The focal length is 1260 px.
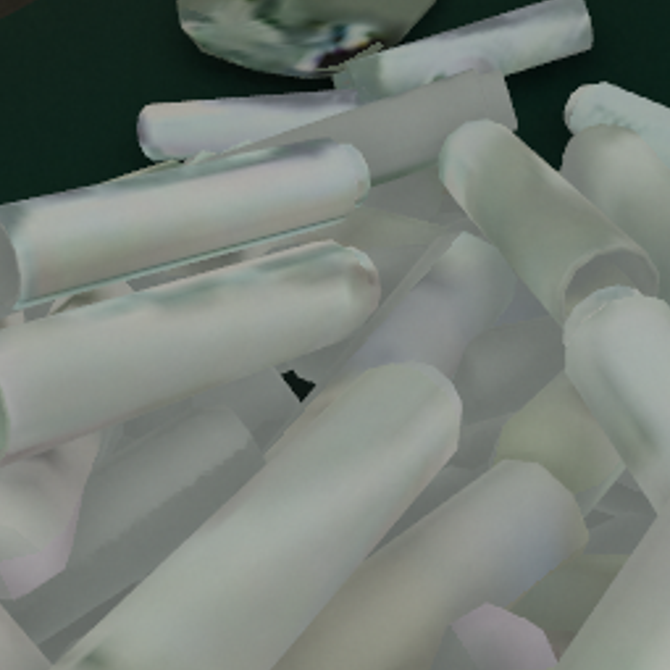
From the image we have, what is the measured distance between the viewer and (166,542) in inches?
7.40

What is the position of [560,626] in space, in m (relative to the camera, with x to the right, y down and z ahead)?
(0.030, 0.039, 0.167)

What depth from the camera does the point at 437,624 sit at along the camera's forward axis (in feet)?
0.526

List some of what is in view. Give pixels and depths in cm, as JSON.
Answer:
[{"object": "whitish cylindrical tube", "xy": [201, 605], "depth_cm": 13.8}]

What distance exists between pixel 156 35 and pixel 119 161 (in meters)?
0.096

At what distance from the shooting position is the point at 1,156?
452 millimetres

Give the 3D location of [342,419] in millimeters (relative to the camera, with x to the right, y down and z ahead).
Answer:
(1, 11, 170)

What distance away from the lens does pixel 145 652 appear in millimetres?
131

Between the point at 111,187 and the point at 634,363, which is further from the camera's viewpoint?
the point at 111,187

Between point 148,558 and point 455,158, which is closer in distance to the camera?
point 148,558

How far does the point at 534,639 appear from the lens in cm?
16.1

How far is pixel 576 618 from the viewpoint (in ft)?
0.550

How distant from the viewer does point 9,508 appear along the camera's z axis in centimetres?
17.0

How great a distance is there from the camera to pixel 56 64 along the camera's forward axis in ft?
1.654

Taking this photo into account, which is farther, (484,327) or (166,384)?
(484,327)

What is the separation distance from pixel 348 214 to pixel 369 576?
11.4cm

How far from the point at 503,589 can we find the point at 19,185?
0.307m

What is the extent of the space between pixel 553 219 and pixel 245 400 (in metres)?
0.063
